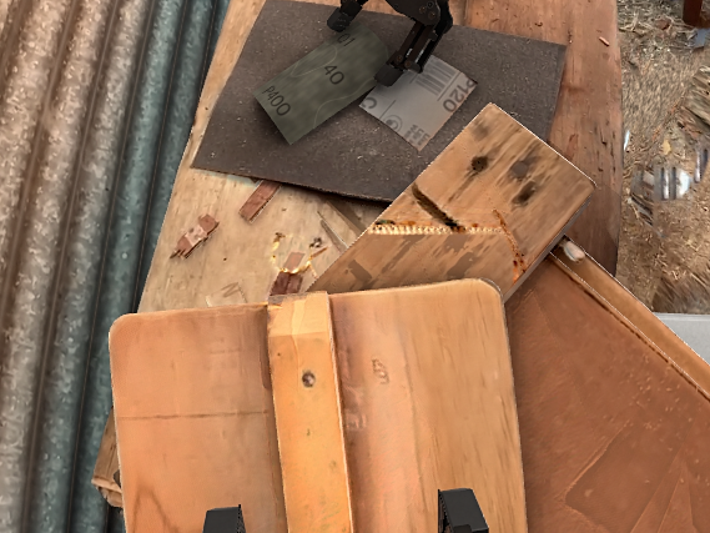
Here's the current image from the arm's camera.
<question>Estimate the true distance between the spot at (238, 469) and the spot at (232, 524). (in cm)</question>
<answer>about 8.2 cm</answer>
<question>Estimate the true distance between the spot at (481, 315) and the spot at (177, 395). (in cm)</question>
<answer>about 11.3 cm</answer>
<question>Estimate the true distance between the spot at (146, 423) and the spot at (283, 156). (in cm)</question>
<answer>about 33.9 cm</answer>
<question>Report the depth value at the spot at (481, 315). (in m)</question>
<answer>about 0.244 m</answer>
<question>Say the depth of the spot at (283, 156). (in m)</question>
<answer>about 0.543 m</answer>
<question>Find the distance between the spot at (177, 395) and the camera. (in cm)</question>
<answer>about 24.0 cm</answer>
